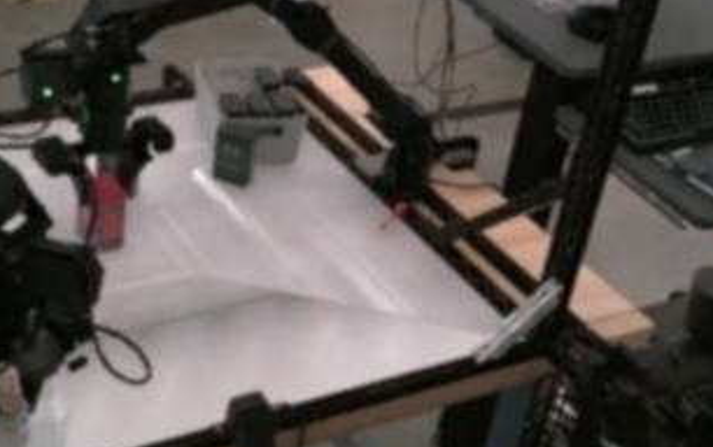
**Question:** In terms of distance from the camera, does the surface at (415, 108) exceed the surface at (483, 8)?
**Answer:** No

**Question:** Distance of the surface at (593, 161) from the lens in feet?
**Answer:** Around 4.8 feet

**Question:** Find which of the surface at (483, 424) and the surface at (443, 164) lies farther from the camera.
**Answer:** The surface at (483, 424)

